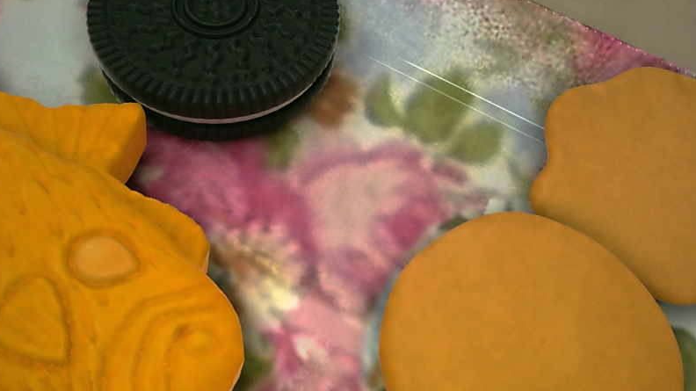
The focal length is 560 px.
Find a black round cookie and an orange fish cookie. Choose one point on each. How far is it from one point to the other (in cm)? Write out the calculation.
Black round cookie: pixel (160, 31), depth ~ 9.9 cm
Orange fish cookie: pixel (39, 210), depth ~ 7.0 cm
Difference in the image plane ~ 3.1 cm
Depth difference = 9.9 - 7.0 = 2.9 cm
Distance = sqrt(difference in the image plane**2 + depth difference**2) = sqrt(3.1**2 + 2.9**2) = 4.2 cm
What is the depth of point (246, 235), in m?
0.09
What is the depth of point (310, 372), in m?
0.08
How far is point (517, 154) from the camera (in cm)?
10.8
